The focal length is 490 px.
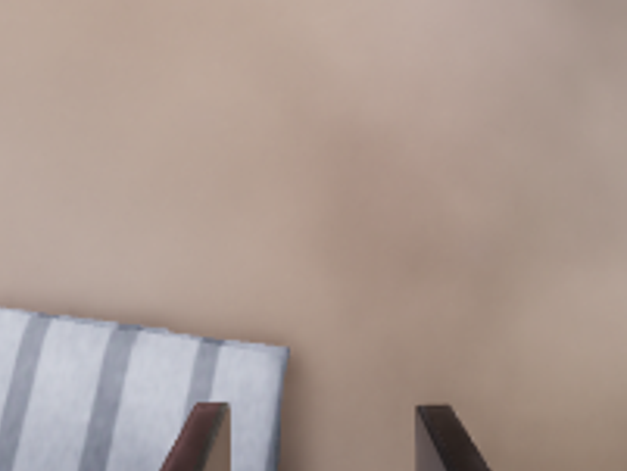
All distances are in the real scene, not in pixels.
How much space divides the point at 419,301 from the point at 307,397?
0.047m

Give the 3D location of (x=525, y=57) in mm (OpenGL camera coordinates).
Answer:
(72, 63, -158)

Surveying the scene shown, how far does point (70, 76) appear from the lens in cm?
15.7

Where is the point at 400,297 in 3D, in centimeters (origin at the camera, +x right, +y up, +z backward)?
(2.8, -1.7, -16.4)

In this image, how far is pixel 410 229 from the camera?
16.2 centimetres

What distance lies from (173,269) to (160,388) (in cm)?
3.5

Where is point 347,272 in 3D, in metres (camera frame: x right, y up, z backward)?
(0.011, -0.009, -0.163)

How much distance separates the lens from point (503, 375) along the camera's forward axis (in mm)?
166

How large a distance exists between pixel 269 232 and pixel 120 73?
0.240 ft

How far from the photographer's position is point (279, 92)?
0.519 ft

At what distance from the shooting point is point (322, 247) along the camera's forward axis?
0.162 meters

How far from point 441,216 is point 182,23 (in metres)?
0.108

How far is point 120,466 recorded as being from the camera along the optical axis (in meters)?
0.155

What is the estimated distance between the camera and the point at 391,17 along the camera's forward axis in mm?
157

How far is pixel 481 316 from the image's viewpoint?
0.539 feet

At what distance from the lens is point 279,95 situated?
0.158 meters
